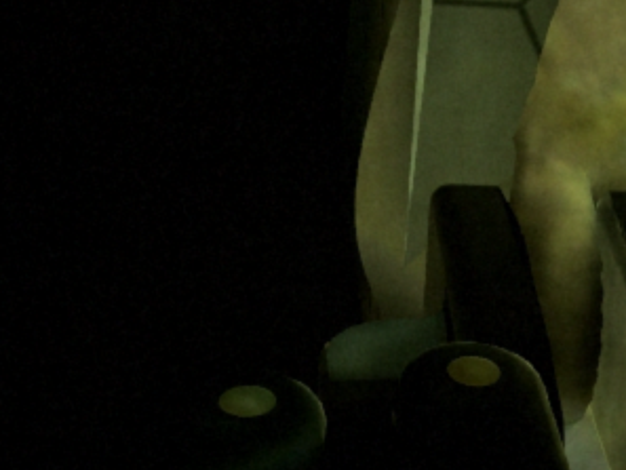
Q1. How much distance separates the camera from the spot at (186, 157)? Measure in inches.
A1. 13.6 inches from the camera.

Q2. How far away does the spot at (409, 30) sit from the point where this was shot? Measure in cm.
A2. Approximately 21.1 centimeters.

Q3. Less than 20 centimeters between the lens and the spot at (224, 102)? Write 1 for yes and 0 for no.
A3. 0

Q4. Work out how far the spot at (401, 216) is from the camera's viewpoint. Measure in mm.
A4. Roughly 214 millimeters.

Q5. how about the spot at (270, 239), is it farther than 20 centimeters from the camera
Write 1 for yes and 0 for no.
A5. 1

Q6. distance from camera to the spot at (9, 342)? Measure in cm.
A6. The depth is 36.5 centimeters.

